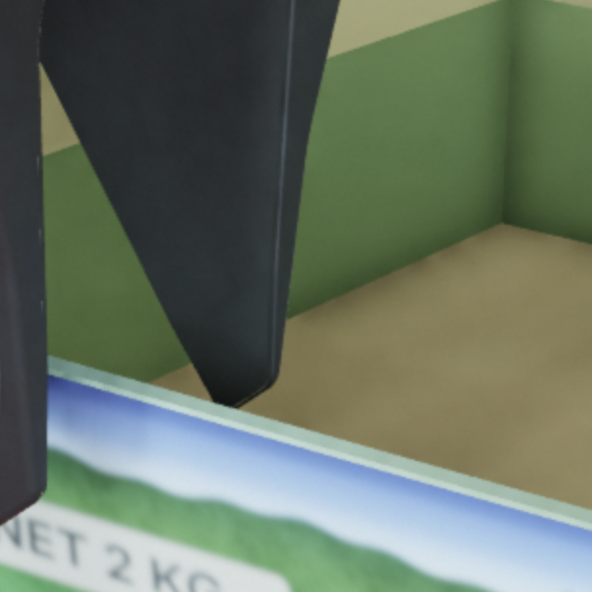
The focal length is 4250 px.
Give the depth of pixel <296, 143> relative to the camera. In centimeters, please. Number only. 59.4
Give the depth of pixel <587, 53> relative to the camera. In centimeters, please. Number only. 83.8
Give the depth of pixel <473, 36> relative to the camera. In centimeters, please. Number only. 84.0
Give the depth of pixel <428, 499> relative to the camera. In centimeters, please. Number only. 55.9
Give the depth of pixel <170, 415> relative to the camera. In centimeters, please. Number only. 58.5
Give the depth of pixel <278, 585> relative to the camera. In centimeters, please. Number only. 58.3
